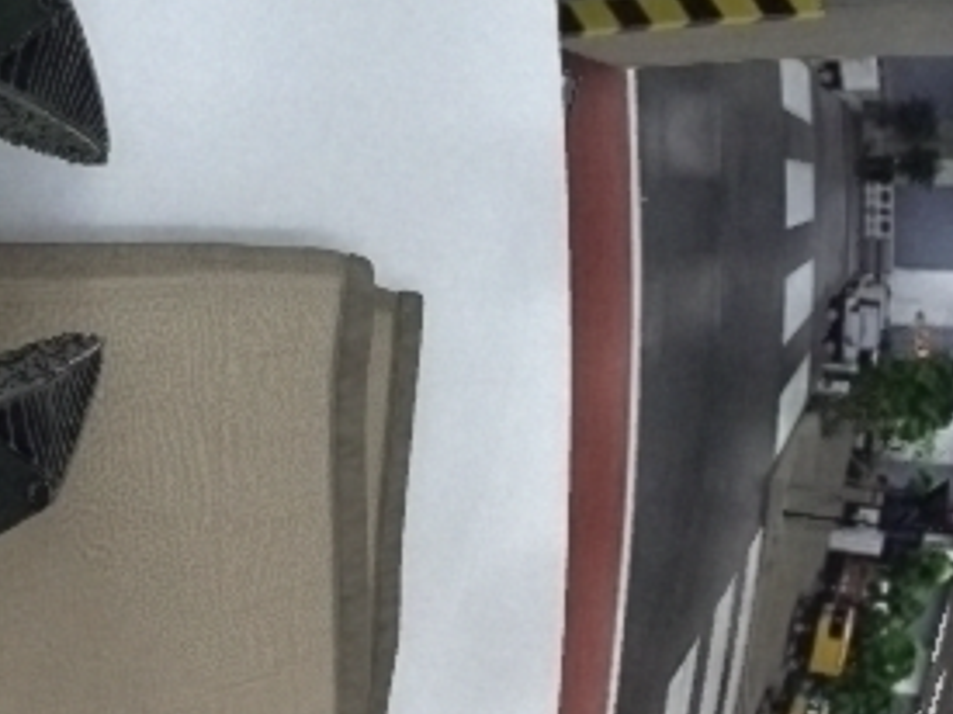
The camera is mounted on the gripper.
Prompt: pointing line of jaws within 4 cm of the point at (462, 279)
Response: No.

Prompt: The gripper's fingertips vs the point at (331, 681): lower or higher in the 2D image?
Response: Higher.

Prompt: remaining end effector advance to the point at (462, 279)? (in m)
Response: 0.189 m forward.

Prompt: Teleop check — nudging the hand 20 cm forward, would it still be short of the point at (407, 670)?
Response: No.

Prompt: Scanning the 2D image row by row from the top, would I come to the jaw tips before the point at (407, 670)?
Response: Yes.

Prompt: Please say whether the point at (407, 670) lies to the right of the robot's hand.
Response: Yes.

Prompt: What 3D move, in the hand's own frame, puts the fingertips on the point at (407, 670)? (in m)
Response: 0.073 m right / 0.199 m down / 0.162 m forward.

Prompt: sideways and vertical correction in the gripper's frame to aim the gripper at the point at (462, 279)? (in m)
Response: 0.095 m right / 0.013 m down.

